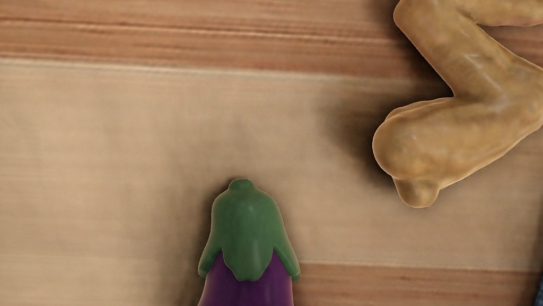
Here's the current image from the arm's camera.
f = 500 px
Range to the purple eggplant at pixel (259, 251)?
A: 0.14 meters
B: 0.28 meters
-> A
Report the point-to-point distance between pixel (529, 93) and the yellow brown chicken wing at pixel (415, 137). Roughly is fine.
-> 0.04 meters
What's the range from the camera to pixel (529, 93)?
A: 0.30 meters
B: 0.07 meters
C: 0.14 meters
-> C
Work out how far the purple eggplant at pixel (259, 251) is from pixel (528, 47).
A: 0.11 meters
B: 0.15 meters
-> A
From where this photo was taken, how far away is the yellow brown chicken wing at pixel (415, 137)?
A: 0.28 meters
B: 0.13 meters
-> B
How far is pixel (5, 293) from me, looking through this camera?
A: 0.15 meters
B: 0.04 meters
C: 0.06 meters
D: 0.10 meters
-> A
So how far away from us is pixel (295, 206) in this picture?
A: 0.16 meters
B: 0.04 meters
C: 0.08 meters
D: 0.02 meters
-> A
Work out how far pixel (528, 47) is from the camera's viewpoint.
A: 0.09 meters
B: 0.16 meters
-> B
